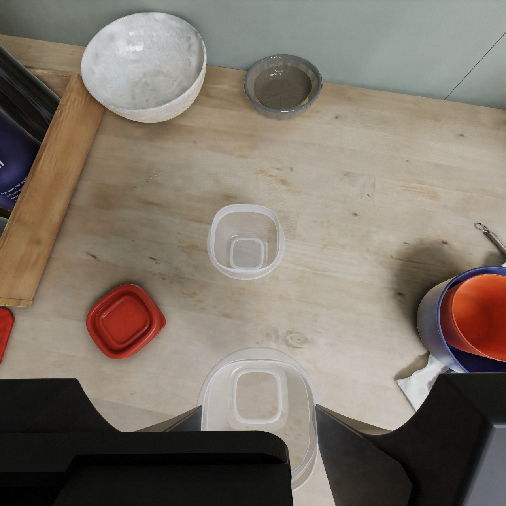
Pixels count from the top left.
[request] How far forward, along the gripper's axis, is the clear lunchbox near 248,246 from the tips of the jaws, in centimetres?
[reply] Moving straight along its axis, the tool tip reaches the level of the clear lunchbox near 248,246 after 16.5 cm.
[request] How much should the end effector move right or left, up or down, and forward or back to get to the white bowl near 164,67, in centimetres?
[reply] The three-part move needed to put the fingertips on the white bowl is 12.5 cm to the left, 26.5 cm up and 29.3 cm forward.
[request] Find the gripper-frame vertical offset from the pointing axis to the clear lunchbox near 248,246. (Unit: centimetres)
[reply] In the end effector frame, the vertical misalignment between the approach axis and the clear lunchbox near 248,246 is 4.8 cm up.
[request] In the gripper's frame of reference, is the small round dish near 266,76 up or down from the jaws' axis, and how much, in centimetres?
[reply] The TCP, moving up or down in the tool frame to center on the small round dish, needs to go 25.1 cm up.
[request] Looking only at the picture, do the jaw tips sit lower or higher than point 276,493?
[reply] The jaw tips are higher in the picture.
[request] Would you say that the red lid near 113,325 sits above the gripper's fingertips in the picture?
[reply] Yes.
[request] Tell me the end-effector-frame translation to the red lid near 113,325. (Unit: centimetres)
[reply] In the end effector's own frame, reaching the red lid near 113,325 takes a move of 14.9 cm to the left, 2.2 cm down and 11.4 cm forward.
